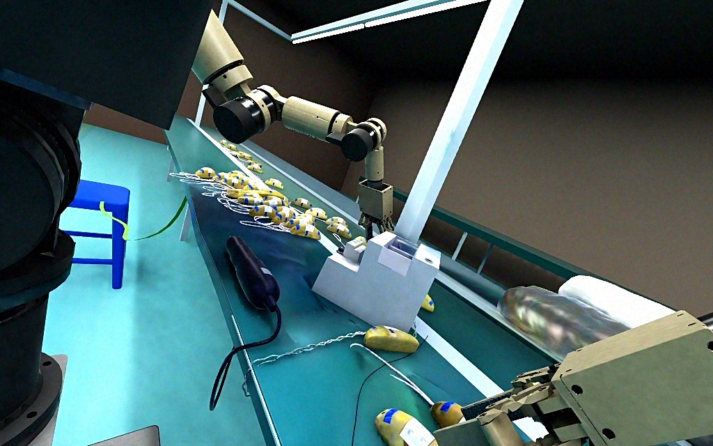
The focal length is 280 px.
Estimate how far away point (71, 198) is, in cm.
22.2
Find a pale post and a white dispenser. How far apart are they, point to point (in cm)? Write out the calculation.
Pale post: pixel (443, 150), depth ≈ 56.1 cm
White dispenser: pixel (375, 270), depth ≈ 47.8 cm
Offset across the image ≈ 27.1 cm
Depth offset = 56.1 - 47.8 = 8.3 cm
Distance = √(offset across the image² + depth offset²) = √(27.1² + 8.3²) = 28.3 cm
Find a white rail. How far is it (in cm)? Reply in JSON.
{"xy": [475, 376], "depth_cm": 44.8}
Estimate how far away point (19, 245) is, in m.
0.17
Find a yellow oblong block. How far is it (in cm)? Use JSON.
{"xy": [455, 416], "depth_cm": 31.4}
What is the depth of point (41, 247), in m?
0.22
